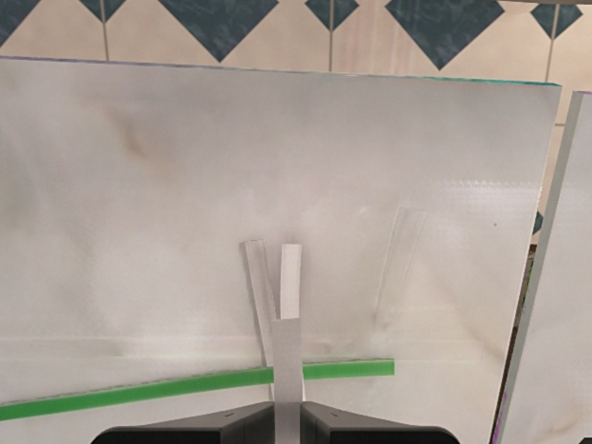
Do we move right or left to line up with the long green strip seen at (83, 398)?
left
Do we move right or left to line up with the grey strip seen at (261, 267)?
left
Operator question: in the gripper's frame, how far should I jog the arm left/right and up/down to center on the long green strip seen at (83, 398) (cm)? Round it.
11 centimetres to the left; 4 centimetres down
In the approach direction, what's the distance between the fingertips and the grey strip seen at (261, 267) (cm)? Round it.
~8 centimetres
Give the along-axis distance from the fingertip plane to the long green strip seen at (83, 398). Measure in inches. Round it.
~4 inches
